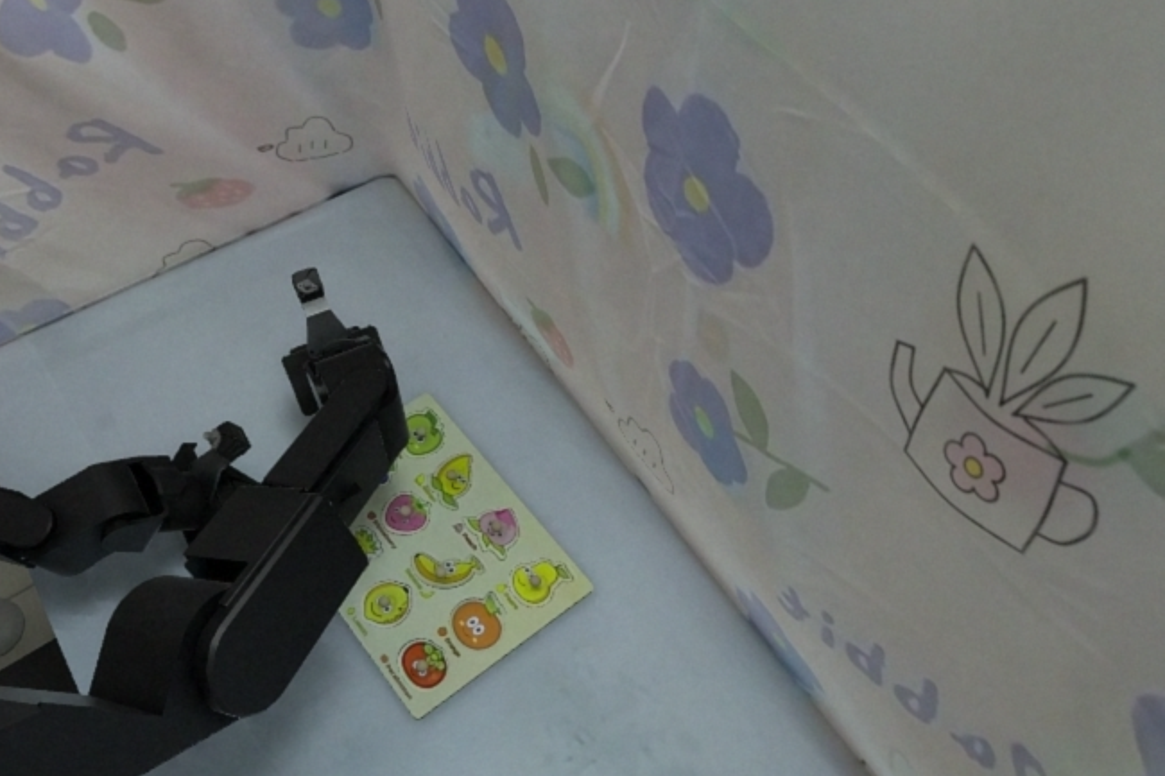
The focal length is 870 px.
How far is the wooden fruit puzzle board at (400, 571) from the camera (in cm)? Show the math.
True size ≈ 22.3 cm
Opposite edges: (341, 616), (510, 489)
Size in pixels = sqrt((510 - 341)^2 + (616 - 489)^2) = 211 px
Distance from the camera = focal length * true size / size in pixels = 870 * 22.3 / 211 = 91.9 cm
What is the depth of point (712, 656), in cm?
86.6
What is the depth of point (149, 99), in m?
0.839
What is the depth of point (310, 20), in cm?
89.4
